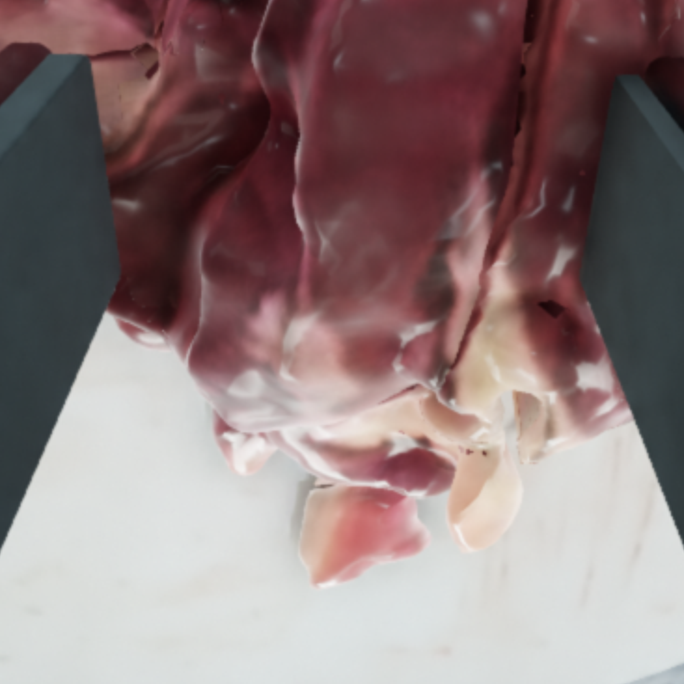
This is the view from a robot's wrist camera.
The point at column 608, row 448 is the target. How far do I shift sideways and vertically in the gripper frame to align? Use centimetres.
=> Right by 5.9 centimetres, down by 11.5 centimetres
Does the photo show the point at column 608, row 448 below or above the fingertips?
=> Below
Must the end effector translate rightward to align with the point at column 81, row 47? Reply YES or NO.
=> NO
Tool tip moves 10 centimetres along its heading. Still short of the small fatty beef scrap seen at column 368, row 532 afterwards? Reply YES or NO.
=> NO
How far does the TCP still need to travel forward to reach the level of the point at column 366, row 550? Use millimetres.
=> 59 millimetres
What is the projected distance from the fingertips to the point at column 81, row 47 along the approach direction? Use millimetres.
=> 18 millimetres
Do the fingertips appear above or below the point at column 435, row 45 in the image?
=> Below
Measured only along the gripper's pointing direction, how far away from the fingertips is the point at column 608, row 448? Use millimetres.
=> 84 millimetres
